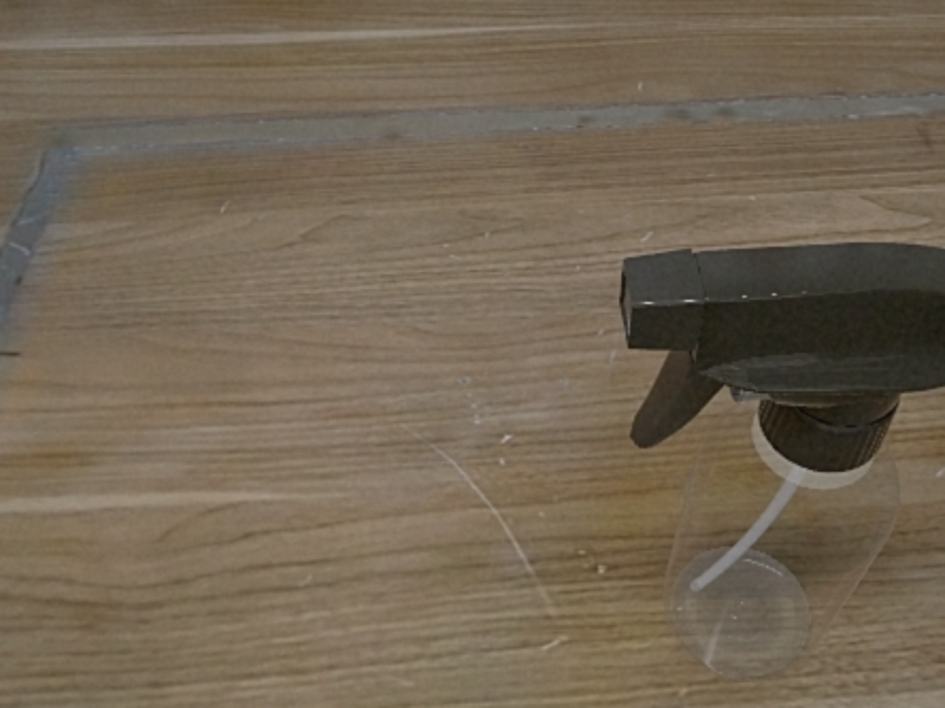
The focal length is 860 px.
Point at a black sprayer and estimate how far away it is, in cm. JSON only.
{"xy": [820, 349], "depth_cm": 18.8}
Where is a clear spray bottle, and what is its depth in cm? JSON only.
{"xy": [820, 538], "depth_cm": 22.8}
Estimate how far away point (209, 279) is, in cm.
43.0
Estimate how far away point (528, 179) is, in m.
0.476
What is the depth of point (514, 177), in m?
0.477
